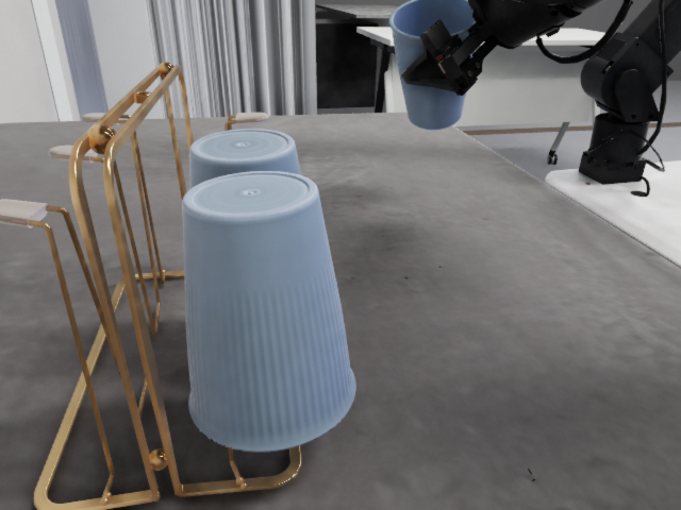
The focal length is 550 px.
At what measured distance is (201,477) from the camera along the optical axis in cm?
28.2

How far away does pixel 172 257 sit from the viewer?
19.63 inches

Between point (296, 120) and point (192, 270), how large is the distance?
789 mm

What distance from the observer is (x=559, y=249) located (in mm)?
532

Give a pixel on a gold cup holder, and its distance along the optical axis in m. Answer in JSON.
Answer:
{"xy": [12, 210], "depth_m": 0.226}

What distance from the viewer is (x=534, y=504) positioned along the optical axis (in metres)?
0.272

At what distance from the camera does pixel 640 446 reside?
30.7cm

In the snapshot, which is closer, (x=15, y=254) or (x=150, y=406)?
(x=150, y=406)

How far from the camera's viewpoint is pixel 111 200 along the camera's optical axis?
0.643 ft

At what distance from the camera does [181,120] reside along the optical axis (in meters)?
0.959

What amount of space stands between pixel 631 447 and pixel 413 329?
0.155m

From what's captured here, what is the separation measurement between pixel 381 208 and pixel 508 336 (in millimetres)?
253

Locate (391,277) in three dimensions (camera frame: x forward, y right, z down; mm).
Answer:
(474, 44, 20)

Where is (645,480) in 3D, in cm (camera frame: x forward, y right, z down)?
(28.6, 15.9, 11.8)

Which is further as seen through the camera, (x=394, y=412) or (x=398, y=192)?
(x=398, y=192)

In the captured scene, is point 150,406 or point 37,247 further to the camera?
point 37,247

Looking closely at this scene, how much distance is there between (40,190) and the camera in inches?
25.26

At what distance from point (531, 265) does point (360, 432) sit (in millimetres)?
266
